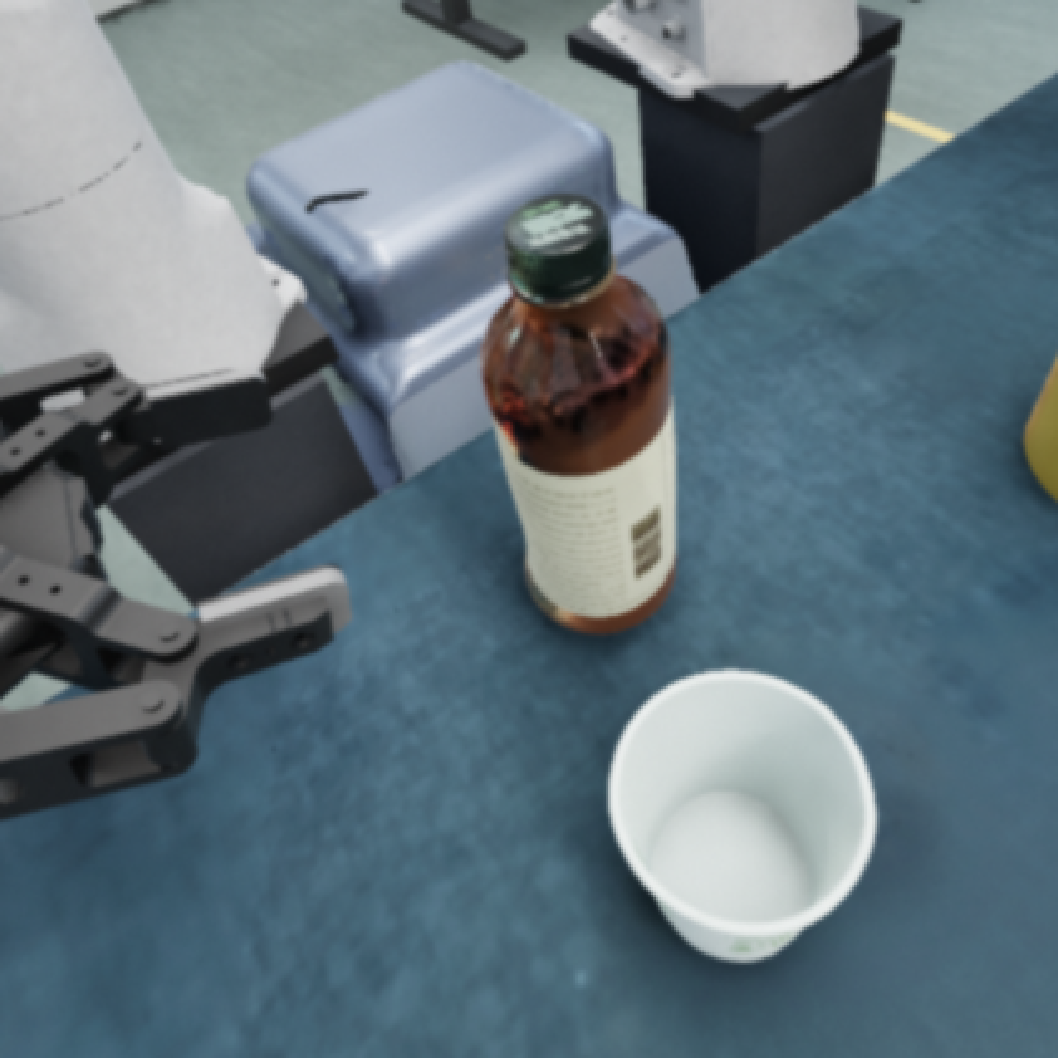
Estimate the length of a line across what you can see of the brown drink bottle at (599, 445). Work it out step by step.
Real size ≈ 6.0 cm
Edges: (500, 450), (673, 442)
Apparent size = √((673 - 500)² + (450 - 442)²) = 173 px
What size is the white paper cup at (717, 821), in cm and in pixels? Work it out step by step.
Real size ≈ 7.2 cm
Edges: (641, 879), (844, 727)
Apparent size = √((844 - 641)² + (879 - 727)²) = 254 px
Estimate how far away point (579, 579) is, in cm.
32.7
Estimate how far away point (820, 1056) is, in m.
0.264
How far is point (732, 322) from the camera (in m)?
0.486
